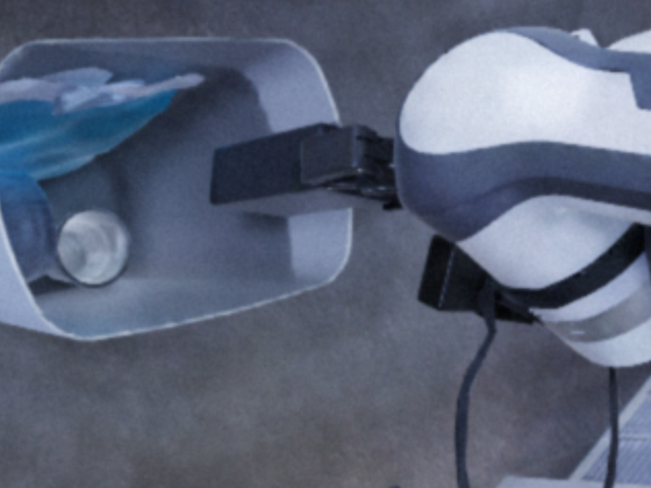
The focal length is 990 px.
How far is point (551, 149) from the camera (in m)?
0.364
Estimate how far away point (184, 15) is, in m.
1.063
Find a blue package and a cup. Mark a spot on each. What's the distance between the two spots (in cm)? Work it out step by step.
Blue package: at (60, 118), depth ≈ 78.1 cm
Cup: at (99, 231), depth ≈ 92.2 cm
Offset across the image ≈ 9.3 cm
Depth offset = 92.2 − 78.1 = 14.1 cm
Distance = √(offset across the image² + depth offset²) = √(9.3² + 14.1²) = 16.9 cm
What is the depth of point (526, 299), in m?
0.440
